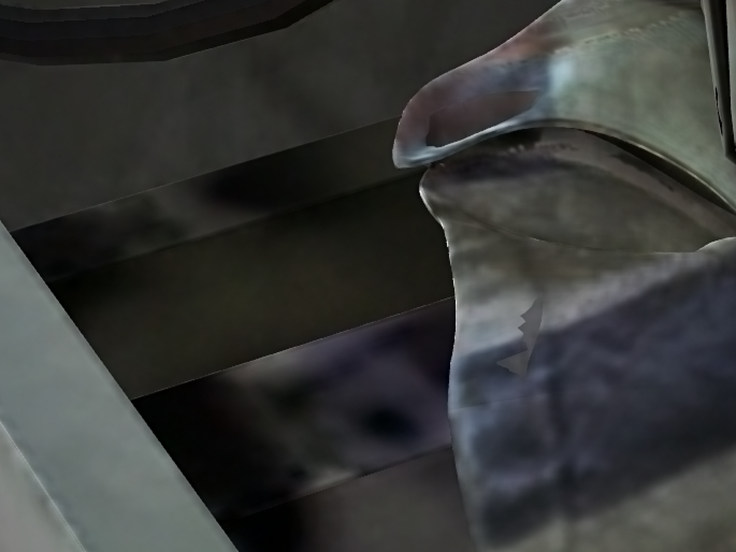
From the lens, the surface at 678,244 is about 16 inches away.
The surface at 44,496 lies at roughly 15 inches from the camera.
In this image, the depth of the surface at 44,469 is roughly 15 inches.
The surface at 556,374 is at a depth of 15 inches.
